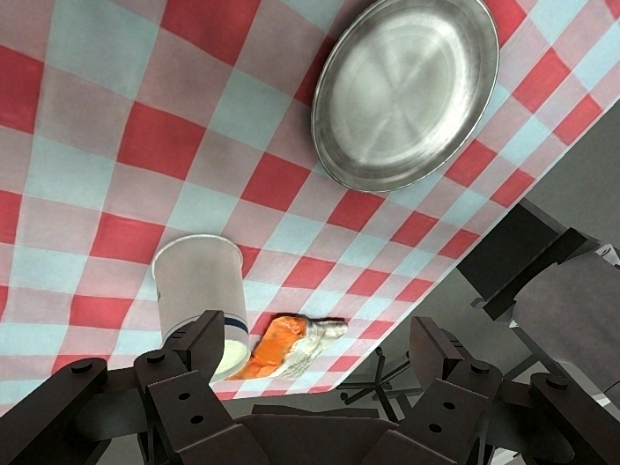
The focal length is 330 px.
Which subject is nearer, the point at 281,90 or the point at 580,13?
the point at 281,90

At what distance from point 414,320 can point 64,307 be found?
26.4 centimetres

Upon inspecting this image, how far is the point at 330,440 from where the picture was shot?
0.073 m

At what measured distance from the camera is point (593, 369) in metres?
0.418

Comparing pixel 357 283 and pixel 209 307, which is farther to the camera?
pixel 357 283

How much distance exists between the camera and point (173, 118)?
0.196 meters

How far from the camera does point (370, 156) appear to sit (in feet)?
0.844

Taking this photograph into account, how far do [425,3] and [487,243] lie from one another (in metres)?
0.429

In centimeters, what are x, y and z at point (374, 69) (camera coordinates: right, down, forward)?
(4.2, -10.5, 21.3)

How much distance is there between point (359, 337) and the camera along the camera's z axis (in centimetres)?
45.6

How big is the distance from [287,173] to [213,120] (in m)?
0.065

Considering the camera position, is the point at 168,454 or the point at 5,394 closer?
the point at 168,454

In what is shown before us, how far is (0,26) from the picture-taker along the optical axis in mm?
148

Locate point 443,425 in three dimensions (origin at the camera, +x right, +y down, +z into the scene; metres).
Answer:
(0.027, 0.040, 0.069)

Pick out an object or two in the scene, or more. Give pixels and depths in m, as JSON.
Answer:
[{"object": "steel plate", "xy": [360, 121], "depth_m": 0.235}]

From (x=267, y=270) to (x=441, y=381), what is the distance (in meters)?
0.236

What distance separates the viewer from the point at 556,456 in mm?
90

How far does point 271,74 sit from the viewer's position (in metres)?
0.197
